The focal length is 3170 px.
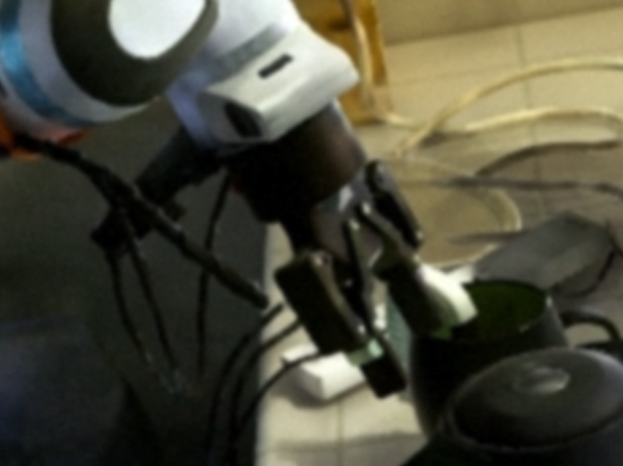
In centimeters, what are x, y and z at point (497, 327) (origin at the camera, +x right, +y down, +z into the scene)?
(11.9, 6.1, 202.8)

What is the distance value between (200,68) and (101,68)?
0.10 metres

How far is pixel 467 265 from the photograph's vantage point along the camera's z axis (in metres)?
2.22

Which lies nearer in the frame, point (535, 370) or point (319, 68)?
point (535, 370)

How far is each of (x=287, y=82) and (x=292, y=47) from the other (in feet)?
0.12

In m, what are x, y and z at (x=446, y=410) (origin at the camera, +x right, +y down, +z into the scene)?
(0.068, 0.089, 1.588)

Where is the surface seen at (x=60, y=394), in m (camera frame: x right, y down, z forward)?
(-0.204, 0.131, 2.573)

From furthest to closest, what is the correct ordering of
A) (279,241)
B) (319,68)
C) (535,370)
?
1. (279,241)
2. (319,68)
3. (535,370)

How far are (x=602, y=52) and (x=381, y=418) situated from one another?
1.996 ft

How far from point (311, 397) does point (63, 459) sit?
0.48m

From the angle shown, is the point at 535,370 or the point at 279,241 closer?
the point at 535,370

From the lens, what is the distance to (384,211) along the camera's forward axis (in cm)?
188.1

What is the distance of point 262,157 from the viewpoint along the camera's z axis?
5.837 feet

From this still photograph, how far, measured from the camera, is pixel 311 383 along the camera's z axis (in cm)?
212.6

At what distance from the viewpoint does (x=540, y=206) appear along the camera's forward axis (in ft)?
7.74

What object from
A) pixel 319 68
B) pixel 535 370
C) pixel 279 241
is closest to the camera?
pixel 535 370

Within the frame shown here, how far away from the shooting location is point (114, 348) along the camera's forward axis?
9.336 feet

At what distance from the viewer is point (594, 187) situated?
7.639 feet

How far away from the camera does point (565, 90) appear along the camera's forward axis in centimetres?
255.0

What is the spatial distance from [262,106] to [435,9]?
39.09 inches

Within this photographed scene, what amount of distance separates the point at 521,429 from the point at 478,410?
3.0 centimetres

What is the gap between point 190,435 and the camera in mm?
2881
